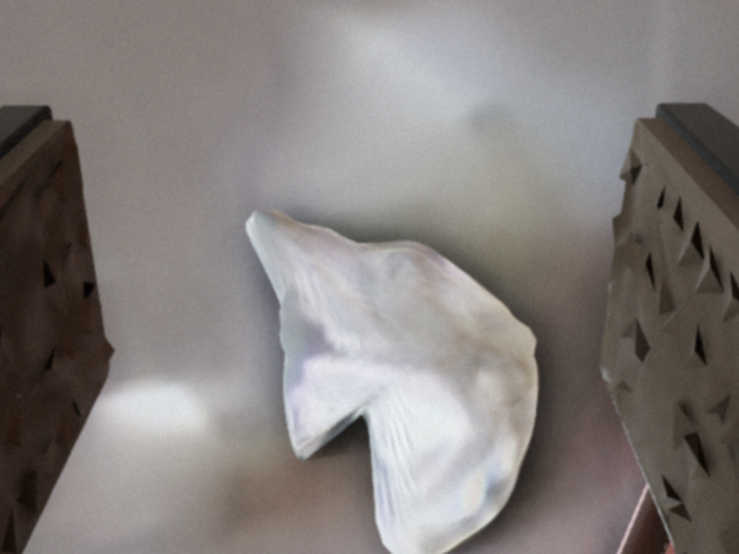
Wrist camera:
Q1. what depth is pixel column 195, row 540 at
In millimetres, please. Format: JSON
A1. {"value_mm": 123}

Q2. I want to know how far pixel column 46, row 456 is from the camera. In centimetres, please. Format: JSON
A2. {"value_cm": 6.9}

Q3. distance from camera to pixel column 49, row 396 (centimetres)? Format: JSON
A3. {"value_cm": 7.1}

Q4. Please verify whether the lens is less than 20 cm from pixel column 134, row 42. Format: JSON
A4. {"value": true}

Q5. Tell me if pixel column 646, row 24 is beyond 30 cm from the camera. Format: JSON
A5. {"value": false}

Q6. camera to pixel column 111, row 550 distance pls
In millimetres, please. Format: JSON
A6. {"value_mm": 123}

